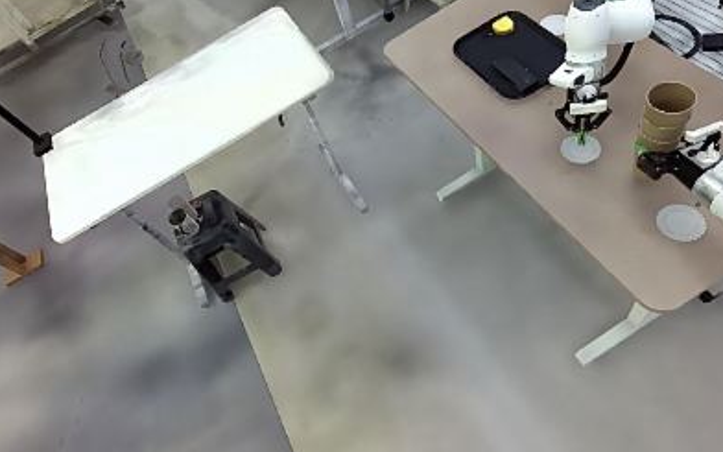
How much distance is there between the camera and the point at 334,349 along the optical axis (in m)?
2.172

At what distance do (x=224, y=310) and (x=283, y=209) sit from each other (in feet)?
1.980

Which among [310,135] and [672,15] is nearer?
[672,15]

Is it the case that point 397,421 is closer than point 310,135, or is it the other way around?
point 397,421

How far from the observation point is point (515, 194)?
231.4 centimetres

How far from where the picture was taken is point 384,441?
6.372ft

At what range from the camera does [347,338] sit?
2.182m

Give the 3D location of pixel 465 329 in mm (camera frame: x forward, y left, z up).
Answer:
(2071, -429, -423)

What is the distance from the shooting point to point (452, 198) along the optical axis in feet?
7.844

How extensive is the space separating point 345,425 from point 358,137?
1488 mm

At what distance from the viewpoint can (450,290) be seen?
7.113 ft

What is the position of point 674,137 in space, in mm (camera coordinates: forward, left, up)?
(1043, -657, 189)

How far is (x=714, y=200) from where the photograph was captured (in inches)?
37.34

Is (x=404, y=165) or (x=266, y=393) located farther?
(x=404, y=165)

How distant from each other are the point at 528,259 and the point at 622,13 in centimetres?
121.6

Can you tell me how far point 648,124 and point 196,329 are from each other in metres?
2.087

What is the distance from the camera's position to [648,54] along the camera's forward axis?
140.7 centimetres
